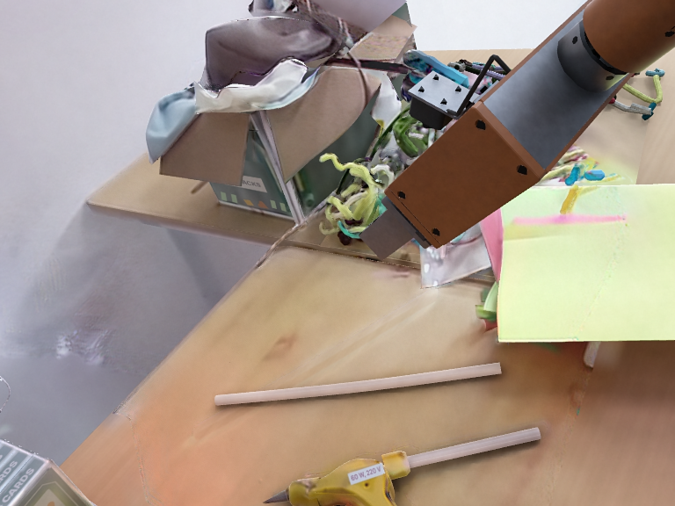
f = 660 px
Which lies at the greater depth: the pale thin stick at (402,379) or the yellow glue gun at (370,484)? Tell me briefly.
My answer is the pale thin stick.
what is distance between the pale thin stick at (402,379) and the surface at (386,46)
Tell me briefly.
52.4 cm
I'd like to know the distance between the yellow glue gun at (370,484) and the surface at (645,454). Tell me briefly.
Best guess: 23.0 cm.
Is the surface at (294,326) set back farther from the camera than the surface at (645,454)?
yes
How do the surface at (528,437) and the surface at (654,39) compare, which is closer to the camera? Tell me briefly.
The surface at (654,39), it seems.
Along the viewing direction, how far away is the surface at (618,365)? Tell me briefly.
Estimated at 62.3 cm.
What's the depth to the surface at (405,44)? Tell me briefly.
I'd say 102.9 cm.
